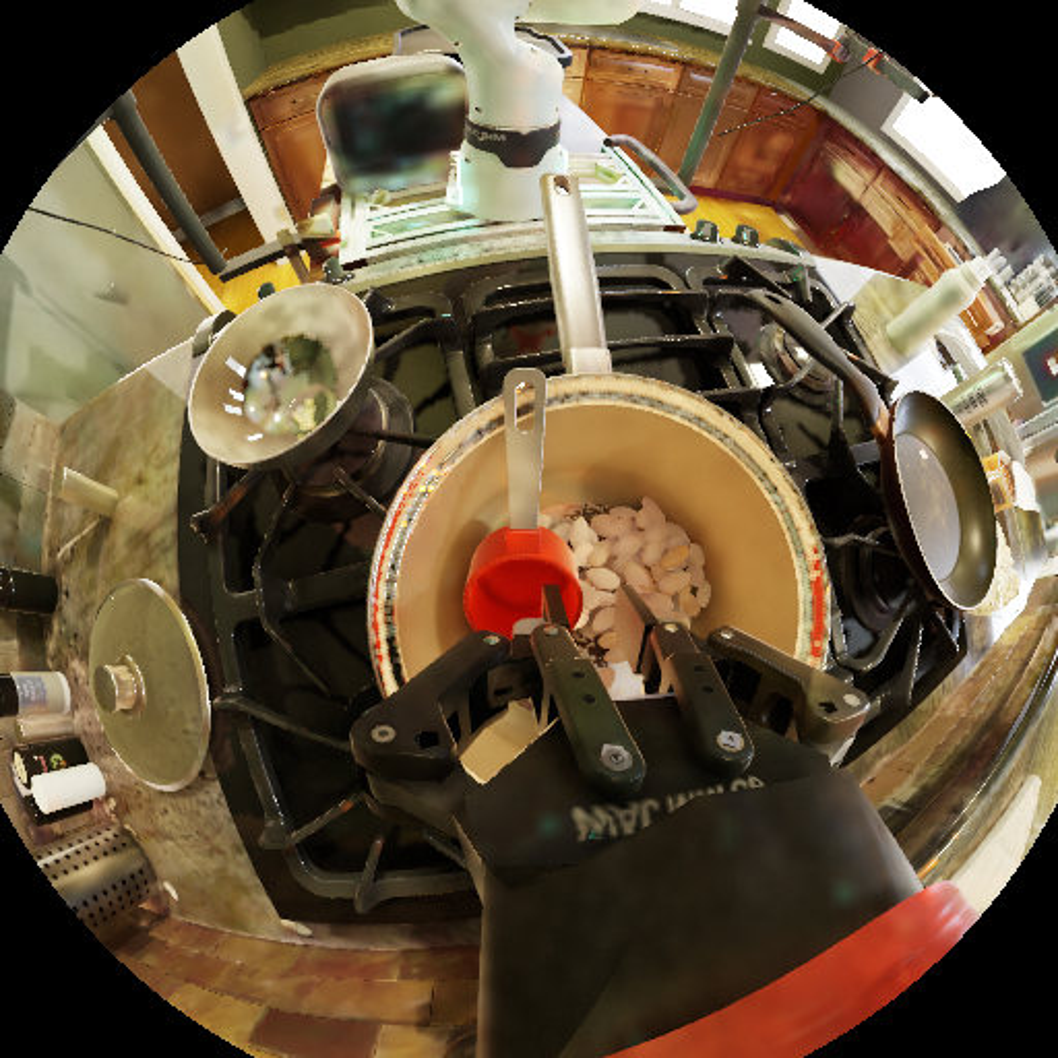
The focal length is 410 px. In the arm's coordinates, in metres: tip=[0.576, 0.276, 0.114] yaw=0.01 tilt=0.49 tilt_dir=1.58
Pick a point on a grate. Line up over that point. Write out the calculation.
Grate: pixel (354, 583)
Spot straight below the gripper: (568, 609)
Offset right in the image ≈ -0.130 m
Offset up in the image ≈ 0.011 m
Image right, in the arm's axes = (cos(yaw), sin(yaw)) = (cos(0.01), sin(0.01)) = (1.000, 0.010)
Image up, in the arm's axes = (-sin(yaw), cos(yaw)) = (-0.010, 1.000)
Move = offset right * image right + offset up * image up = -0.130 * (1.000, 0.010) + 0.011 * (-0.010, 1.000) = (-0.130, 0.010) m
New position = tip + move = (0.576, 0.276) + (-0.130, 0.010) = (0.446, 0.286) m
Length of the move = sqrt((-0.130)^2 + 0.010^2) = 0.130 m
Lined up to begin with (within 0.02 m)? 0.130 >= 0.02, so no
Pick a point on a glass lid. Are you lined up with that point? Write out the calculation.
Glass lid: pixel (151, 740)
Spot straight below the gripper: (568, 609)
Offset right in the image ≈ -0.328 m
Offset up in the image ≈ -0.138 m
Image right, in the arm's axes = (cos(yaw), sin(yaw)) = (cos(0.01), sin(0.01)) = (1.000, 0.010)
Image up, in the arm's axes = (-sin(yaw), cos(yaw)) = (-0.010, 1.000)
Move = offset right * image right + offset up * image up = -0.328 * (1.000, 0.010) + (-0.138) * (-0.010, 1.000) = (-0.327, -0.141) m
New position = tip + move = (0.576, 0.276) + (-0.327, -0.141) = (0.249, 0.135) m
Length of the move = sqrt((-0.327)^2 + (-0.141)^2) = 0.356 m
Lined up (within 0.02 m)? 0.356 >= 0.02, so no
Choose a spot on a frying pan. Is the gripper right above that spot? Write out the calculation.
Frying pan: pixel (930, 494)
Spot straight below the gripper: (568, 609)
Offset right in the image ≈ 0.359 m
Offset up in the image ≈ 0.088 m
Image right, in the arm's axes = (cos(yaw), sin(yaw)) = (cos(0.01), sin(0.01)) = (1.000, 0.010)
Image up, in the arm's axes = (-sin(yaw), cos(yaw)) = (-0.010, 1.000)
Move = offset right * image right + offset up * image up = 0.359 * (1.000, 0.010) + 0.088 * (-0.010, 1.000) = (0.358, 0.092) m
New position = tip + move = (0.576, 0.276) + (0.358, 0.092) = (0.934, 0.368) m
Length of the move = sqrt(0.358^2 + 0.092^2) = 0.370 m
Lined up (within 0.02 m)? 0.370 >= 0.02, so no
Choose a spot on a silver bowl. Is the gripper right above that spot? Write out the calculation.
Silver bowl: pixel (290, 385)
Spot straight below the gripper: (568, 609)
Offset right in the image ≈ -0.190 m
Offset up in the image ≈ 0.141 m
Image right, in the arm's axes = (cos(yaw), sin(yaw)) = (cos(0.01), sin(0.01)) = (1.000, 0.010)
Image up, in the arm's axes = (-sin(yaw), cos(yaw)) = (-0.010, 1.000)
Move = offset right * image right + offset up * image up = -0.190 * (1.000, 0.010) + 0.141 * (-0.010, 1.000) = (-0.191, 0.139) m
New position = tip + move = (0.576, 0.276) + (-0.191, 0.139) = (0.385, 0.415) m
Length of the move = sqrt((-0.191)^2 + 0.139^2) = 0.236 m
Lined up (within 0.02 m)? 0.236 >= 0.02, so no
